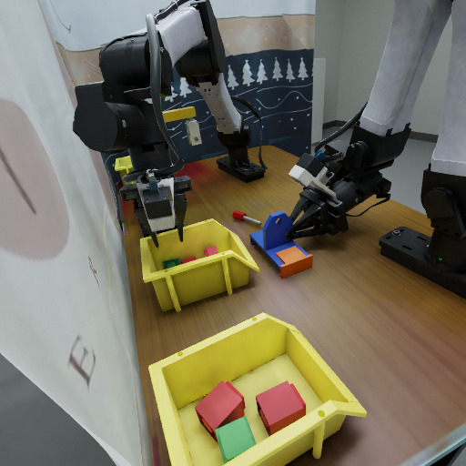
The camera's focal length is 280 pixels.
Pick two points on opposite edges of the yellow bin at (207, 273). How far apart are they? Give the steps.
True span ~ 12.9 cm
Edges: (185, 226), (208, 296)
Span in pixels = sqrt((208 - 185)**2 + (296 - 226)**2) = 74 px
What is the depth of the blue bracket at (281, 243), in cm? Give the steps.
True span ~ 10.5 cm
Edges: (264, 224), (305, 270)
Span in pixels = sqrt((305 - 264)**2 + (270 - 224)**2) = 62 px
Depth = focal length * true span / span in pixels = 280 * 10.5 / 62 = 47.4 cm
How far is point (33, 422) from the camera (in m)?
1.055
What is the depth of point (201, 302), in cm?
45.4
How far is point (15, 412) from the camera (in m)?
1.095
